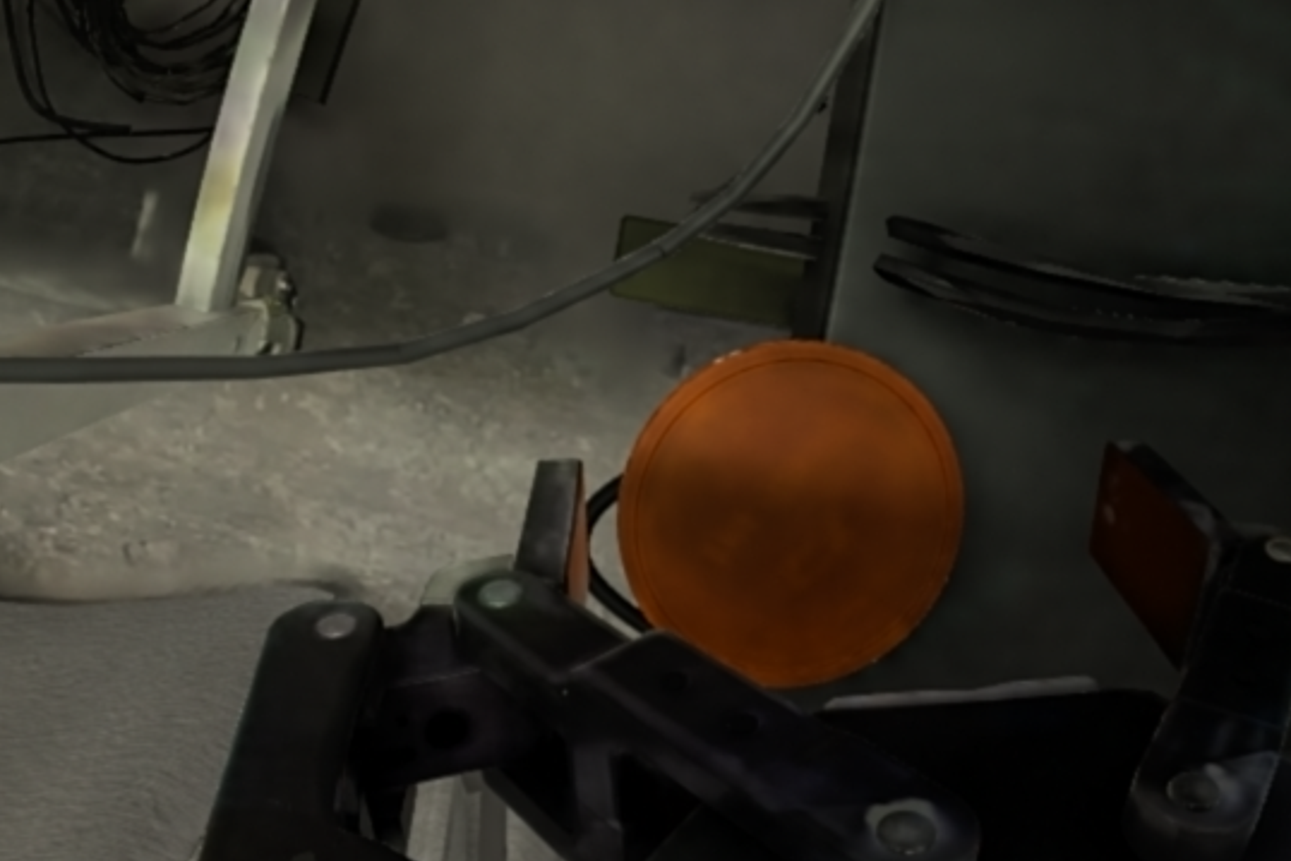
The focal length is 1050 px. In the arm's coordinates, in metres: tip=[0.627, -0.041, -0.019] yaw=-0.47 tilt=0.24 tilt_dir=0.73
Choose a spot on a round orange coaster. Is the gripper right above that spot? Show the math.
Round orange coaster: at (721, 538)
Spot straight below the gripper: (815, 457)
Offset right in the image: about -0.018 m
Offset up in the image: about -0.015 m
Image right, in the arm's axes = (cos(yaw), sin(yaw)) = (cos(-0.47), sin(-0.47)) = (0.892, -0.453)
Image up, in the arm's axes = (-sin(yaw), cos(yaw)) = (0.453, 0.892)
Move = offset right * image right + offset up * image up = -0.018 * (0.892, -0.453) + (-0.015) * (0.453, 0.892) = (-0.023, -0.005) m
Goal = tip + move = (0.627, -0.041) + (-0.023, -0.005) = (0.604, -0.046) m
Distance to move = sqrt((-0.023)^2 + (-0.005)^2) = 0.024 m
Lined up (within 0.02 m)? 0.024 >= 0.02, so no
